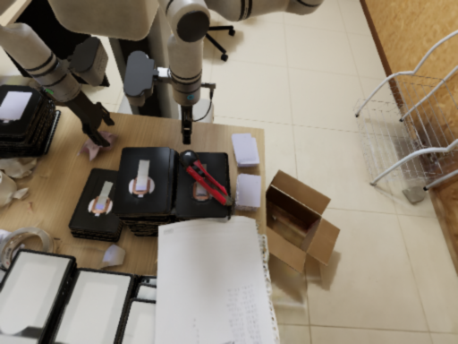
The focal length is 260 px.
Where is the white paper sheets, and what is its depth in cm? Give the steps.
Pixel: (219, 306)
Edge pixels: (156, 279), (269, 279)
Apparent span = 269 - 156 = 113 px
Physical span ~ 20.3 cm
Distance = focal length * physical span / apparent span = 260 * 20.3 / 113 = 46.7 cm
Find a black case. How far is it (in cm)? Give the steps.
Pixel: (146, 201)
Edge pixels: (117, 179), (168, 182)
Apparent span = sqrt((168 - 117)**2 + (182 - 179)**2) = 51 px
Physical span ~ 10.1 cm
Distance = focal length * physical span / apparent span = 260 * 10.1 / 51 = 51.5 cm
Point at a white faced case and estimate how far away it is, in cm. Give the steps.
Pixel: (88, 301)
Edge pixels: (64, 301), (124, 317)
Apparent span = sqrt((124 - 64)**2 + (317 - 301)**2) = 62 px
Physical span ~ 10.3 cm
Distance = focal length * physical span / apparent span = 260 * 10.3 / 62 = 43.2 cm
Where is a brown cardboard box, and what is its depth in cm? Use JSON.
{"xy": [292, 237], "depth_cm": 139.4}
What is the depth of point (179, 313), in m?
0.432
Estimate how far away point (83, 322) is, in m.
0.414
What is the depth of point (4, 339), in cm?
39.2
